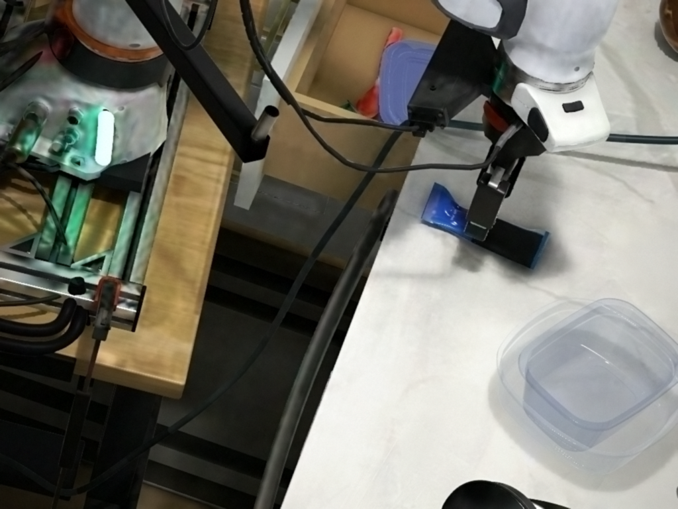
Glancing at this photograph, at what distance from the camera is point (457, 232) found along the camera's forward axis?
91.29 inches

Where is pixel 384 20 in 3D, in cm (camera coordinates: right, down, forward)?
(5.5, -28.2, 282.3)

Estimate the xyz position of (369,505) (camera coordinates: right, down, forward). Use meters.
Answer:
(0.027, 0.223, 2.085)

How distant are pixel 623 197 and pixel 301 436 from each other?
0.988 metres

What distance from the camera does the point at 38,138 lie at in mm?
2483

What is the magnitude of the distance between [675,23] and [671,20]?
63mm

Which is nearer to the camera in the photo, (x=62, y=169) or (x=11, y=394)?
(x=62, y=169)

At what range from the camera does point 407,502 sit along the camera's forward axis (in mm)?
2096

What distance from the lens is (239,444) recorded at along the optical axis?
3.250 meters

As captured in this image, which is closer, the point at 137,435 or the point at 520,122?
the point at 520,122

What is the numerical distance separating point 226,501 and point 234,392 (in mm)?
191

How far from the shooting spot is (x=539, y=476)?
214.4 centimetres

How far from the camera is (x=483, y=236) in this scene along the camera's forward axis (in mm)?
2282

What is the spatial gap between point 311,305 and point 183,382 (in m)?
1.072

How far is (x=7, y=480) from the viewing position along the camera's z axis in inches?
117.71

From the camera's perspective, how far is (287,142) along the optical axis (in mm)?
2581

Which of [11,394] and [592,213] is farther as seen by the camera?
[11,394]
